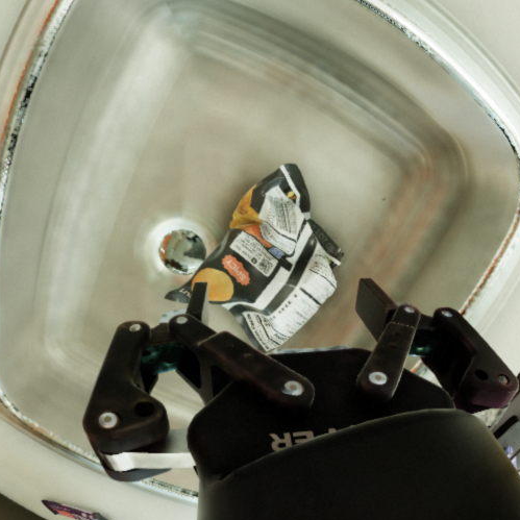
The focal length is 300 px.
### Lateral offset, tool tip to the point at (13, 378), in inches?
left by 10.2in

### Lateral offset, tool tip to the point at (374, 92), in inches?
right by 3.1in

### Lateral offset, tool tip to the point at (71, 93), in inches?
left by 5.4in

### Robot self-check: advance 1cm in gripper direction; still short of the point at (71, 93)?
yes

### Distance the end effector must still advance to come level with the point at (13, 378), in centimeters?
1.9cm

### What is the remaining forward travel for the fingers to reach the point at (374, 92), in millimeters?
58mm

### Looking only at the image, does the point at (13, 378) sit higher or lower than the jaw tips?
lower

